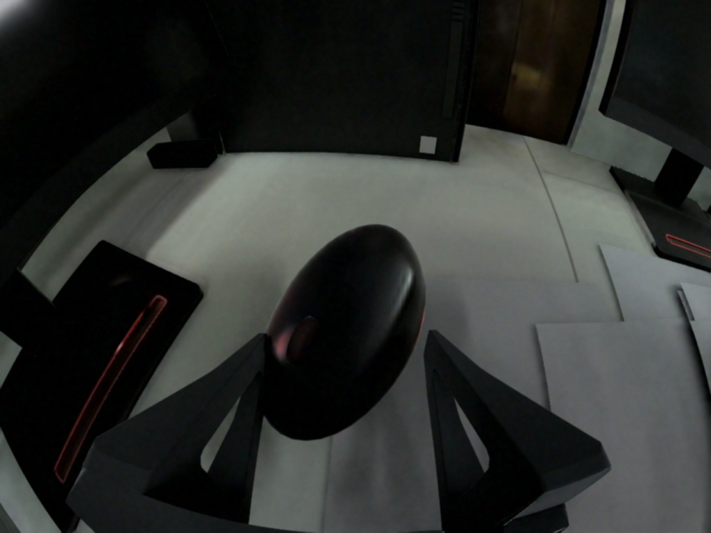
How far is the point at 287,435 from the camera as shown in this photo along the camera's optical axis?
99 millimetres

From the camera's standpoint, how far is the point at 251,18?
0.215m

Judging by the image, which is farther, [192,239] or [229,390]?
[192,239]

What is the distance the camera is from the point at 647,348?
0.160 meters

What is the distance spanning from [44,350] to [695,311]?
24.00 inches

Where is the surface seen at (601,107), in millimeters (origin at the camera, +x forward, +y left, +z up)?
(182, -215, 139)

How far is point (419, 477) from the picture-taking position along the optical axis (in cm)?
13.3

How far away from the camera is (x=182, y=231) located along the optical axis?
26.3 centimetres

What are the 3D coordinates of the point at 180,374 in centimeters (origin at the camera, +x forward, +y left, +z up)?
(17.4, 11.7, -7.3)

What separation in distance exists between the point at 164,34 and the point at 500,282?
0.310 metres

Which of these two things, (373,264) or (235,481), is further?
(373,264)

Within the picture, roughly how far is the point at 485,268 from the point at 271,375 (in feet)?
0.596

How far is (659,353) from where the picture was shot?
6.09 inches

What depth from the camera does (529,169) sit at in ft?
1.030

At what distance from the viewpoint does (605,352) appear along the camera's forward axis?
0.164 metres

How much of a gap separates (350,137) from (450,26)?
0.520 ft

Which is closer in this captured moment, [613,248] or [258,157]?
[613,248]
